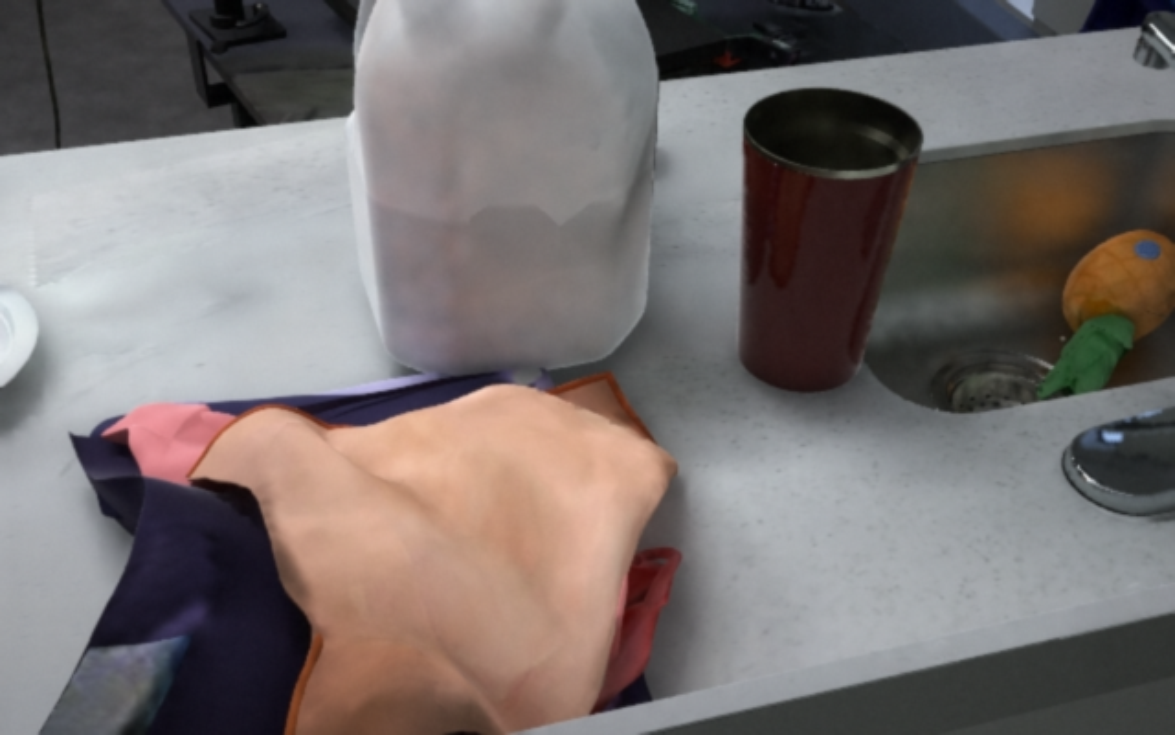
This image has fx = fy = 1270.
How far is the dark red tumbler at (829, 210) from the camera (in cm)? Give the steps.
Actual span ≈ 15.9 cm
Edge pixels: (824, 391), (834, 88)
Span in the image = √((834 - 824)² + (391 - 88)²) = 303 px
Distance = focal length × actual span / span in the image = 1270 × 15.9 / 303 = 66.6 cm
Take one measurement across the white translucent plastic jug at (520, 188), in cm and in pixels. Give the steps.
Actual span ≈ 15.5 cm
Edge pixels: (351, 188), (653, 188)
Span in the image = 653 - 351 = 302 px
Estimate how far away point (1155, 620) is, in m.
0.429
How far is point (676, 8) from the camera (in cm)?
117.5
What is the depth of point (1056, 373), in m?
0.926
